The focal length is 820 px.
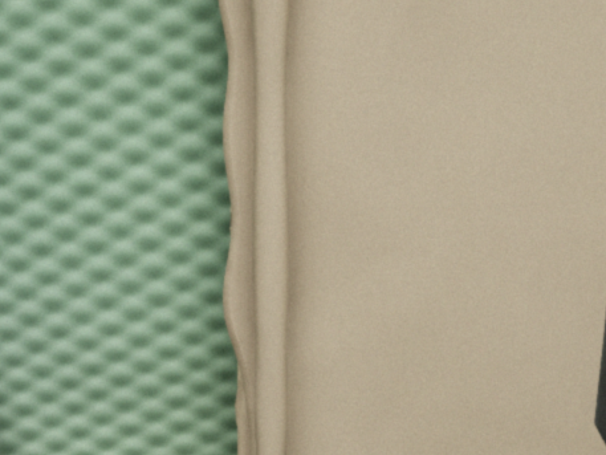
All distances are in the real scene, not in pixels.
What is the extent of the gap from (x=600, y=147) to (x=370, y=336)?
5.8 cm

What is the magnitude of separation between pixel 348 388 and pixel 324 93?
0.197 feet

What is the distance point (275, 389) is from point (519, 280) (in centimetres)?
5.3

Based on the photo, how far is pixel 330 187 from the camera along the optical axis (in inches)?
6.27

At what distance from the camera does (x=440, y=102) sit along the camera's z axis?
6.16 inches

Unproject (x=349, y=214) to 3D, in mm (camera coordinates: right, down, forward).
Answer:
(9, -3, 161)

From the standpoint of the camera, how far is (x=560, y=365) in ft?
0.54

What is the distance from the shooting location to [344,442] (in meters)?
0.17

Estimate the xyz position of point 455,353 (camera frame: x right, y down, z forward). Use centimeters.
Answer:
(3.1, 2.5, 16.6)

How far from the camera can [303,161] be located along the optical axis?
0.16m

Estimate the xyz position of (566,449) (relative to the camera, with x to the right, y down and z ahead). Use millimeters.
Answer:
(55, 46, 169)

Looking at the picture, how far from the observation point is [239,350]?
6.56 inches

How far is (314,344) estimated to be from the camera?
167 millimetres

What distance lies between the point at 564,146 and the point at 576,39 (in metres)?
0.02

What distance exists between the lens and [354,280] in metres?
0.17

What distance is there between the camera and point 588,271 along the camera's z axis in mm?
162

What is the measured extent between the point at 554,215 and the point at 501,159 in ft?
0.05

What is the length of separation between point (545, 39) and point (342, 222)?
0.169 feet
